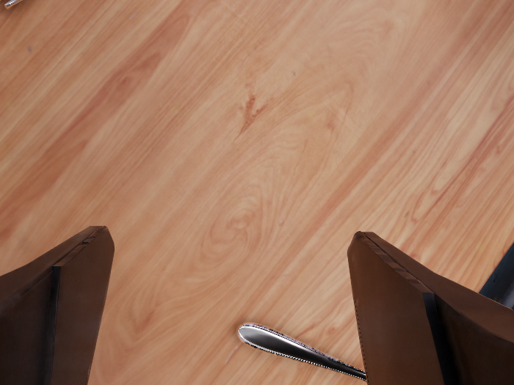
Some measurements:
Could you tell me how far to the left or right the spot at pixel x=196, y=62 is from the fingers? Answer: left 23 millimetres
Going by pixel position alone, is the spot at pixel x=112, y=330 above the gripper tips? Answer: no
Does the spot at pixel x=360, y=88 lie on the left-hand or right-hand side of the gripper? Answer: right
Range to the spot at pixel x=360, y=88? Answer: 333 millimetres
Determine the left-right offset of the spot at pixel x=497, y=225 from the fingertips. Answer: right 186 millimetres
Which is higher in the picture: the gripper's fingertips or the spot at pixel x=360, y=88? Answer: the spot at pixel x=360, y=88
